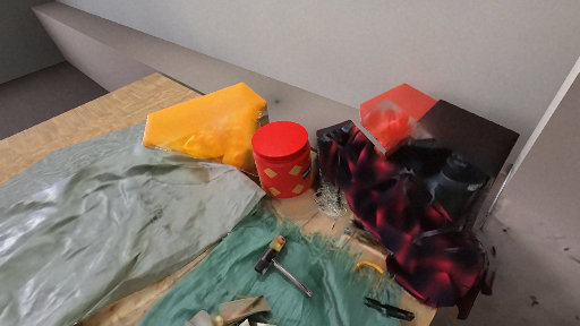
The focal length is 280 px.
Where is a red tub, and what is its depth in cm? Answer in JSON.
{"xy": [297, 172], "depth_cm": 78.7}
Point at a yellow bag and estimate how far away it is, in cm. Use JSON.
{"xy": [211, 120], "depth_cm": 92.4}
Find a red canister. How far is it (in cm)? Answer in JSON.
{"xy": [271, 145], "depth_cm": 76.8}
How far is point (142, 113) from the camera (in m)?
1.320
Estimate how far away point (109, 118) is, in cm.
132.2
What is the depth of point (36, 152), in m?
1.181
